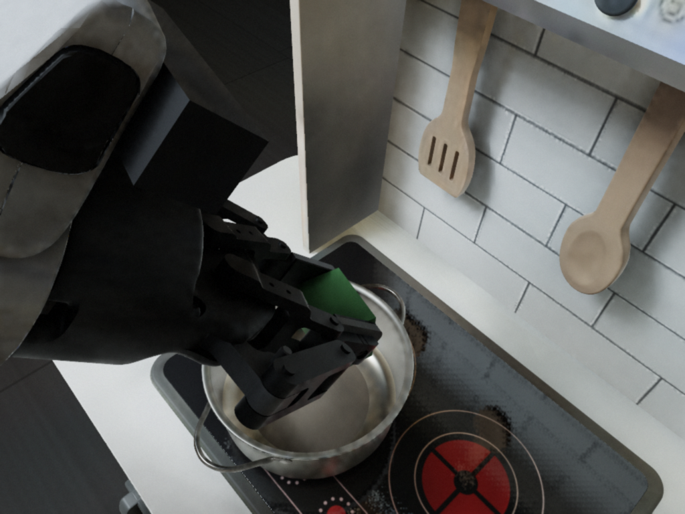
Q1. is the wooden slotted spatula located at (x=443, y=158) more distant from the lens than the spot at pixel (x=232, y=237)
(Y/N)
A1. Y

Q2. Distance from camera: which is greater, the spot at pixel (x=160, y=0) or the spot at pixel (x=299, y=318)?
A2. the spot at pixel (x=160, y=0)

Q3. What distance is there between the wooden spoon located at (x=659, y=128) and the wooden slotted spatula located at (x=443, y=158)?
A3. 5.8 inches

Q4. Can you tell how far the wooden spoon located at (x=659, y=128) is from the camera?
A4. 9.3 inches

Q5. What depth would a depth sensor at the camera report for the spot at pixel (x=41, y=226)?
A5. 5.3 inches

Q6. Which is further into the scene, the spot at pixel (x=495, y=82) or the spot at pixel (x=249, y=266)?
A6. the spot at pixel (x=495, y=82)

